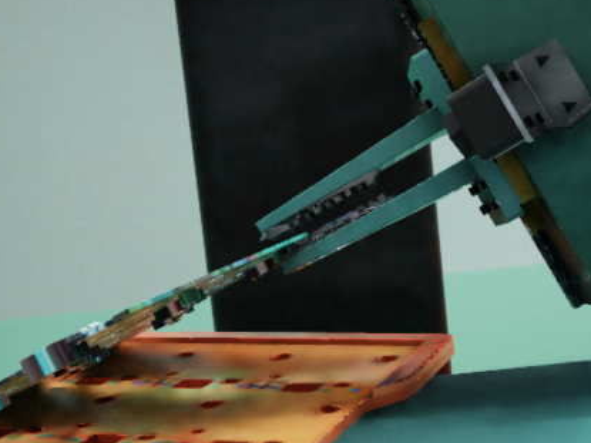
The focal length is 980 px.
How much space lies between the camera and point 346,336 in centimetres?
44.0

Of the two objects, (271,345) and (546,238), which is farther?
(271,345)

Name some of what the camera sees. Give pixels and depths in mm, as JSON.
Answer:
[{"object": "green circuit board", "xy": [255, 267], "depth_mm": 374}]

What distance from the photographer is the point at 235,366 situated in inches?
16.73

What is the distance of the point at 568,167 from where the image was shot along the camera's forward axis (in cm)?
32.7

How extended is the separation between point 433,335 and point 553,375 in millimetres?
63

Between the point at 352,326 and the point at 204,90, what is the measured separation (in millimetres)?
161

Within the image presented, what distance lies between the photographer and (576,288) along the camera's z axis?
353 mm

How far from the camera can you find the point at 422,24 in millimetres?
337

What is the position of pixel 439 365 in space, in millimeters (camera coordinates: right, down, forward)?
(59, 59, 402)

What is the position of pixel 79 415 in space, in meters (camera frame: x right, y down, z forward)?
(-0.083, 0.074, 0.384)

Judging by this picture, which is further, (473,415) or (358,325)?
(358,325)

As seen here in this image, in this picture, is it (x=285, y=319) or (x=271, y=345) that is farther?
(x=285, y=319)

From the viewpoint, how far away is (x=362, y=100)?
1.812 feet

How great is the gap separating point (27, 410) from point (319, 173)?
228mm

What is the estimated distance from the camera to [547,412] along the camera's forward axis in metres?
0.341

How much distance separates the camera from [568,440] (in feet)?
1.030

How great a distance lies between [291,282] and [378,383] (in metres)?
0.200
